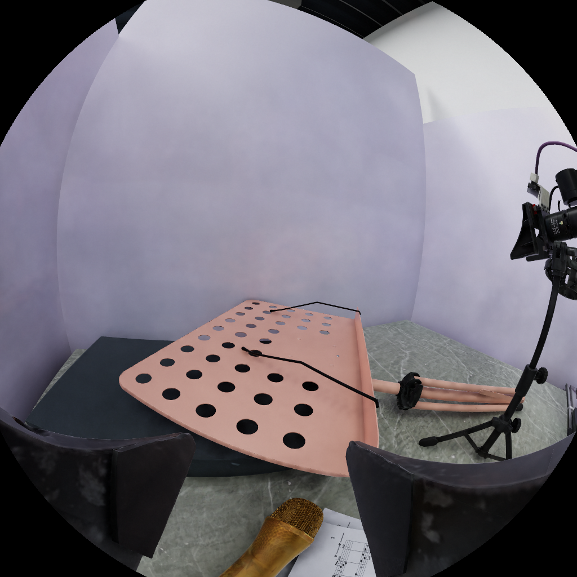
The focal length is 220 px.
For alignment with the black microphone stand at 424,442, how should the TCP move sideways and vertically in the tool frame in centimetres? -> Right by 20.8 cm, down by 18.5 cm
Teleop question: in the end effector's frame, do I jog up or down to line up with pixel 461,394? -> Down
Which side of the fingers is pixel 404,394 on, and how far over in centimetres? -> Right by 19.3 cm
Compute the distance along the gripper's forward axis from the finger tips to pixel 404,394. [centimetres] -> 17.7 cm
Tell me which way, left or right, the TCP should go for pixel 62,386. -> Left
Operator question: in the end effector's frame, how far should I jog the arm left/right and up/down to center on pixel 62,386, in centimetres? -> Left by 33.4 cm, down by 10.4 cm
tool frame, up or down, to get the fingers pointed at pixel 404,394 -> Down
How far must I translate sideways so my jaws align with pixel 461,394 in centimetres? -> Right by 31.0 cm
